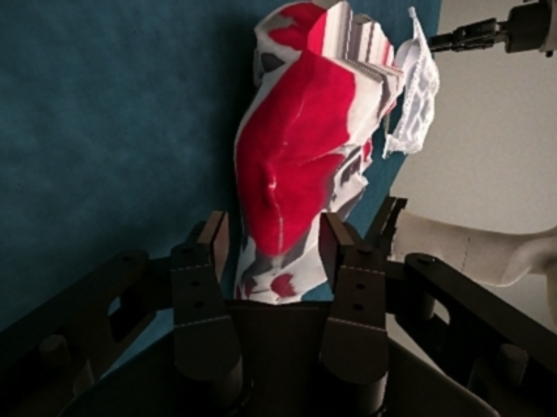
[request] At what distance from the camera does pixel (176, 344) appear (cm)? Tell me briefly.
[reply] The camera sees pixel (176, 344) at a depth of 6.0 cm.
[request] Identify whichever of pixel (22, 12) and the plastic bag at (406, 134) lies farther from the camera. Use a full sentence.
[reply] Between pixel (22, 12) and the plastic bag at (406, 134), the greater distance from the camera belongs to the plastic bag at (406, 134).
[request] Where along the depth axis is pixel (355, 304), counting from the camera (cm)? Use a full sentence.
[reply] Seen from the camera, pixel (355, 304) lies at a depth of 7.8 cm.
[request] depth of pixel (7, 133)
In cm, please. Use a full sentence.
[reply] From the viewpoint of this photo, pixel (7, 133) is 9.4 cm away.
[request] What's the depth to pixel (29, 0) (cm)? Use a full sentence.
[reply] In this image, the depth of pixel (29, 0) is roughly 9.3 cm.
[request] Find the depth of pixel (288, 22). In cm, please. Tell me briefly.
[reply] The camera sees pixel (288, 22) at a depth of 13.4 cm.
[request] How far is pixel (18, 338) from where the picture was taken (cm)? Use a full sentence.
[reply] From where the picture was taken, pixel (18, 338) is about 7.0 cm away.
